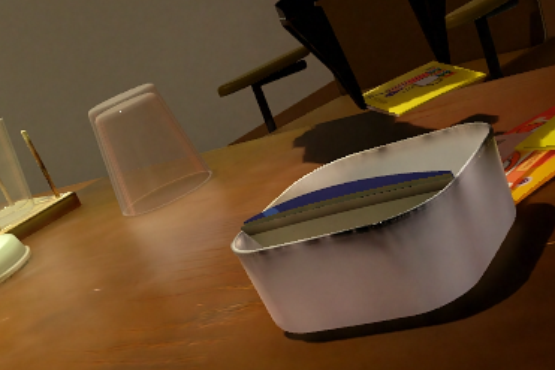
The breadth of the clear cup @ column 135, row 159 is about 3 in.
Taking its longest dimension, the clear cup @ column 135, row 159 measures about 5 in.
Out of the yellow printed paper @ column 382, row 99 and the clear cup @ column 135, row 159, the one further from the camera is the clear cup.
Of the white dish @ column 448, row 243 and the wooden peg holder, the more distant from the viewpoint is the wooden peg holder.
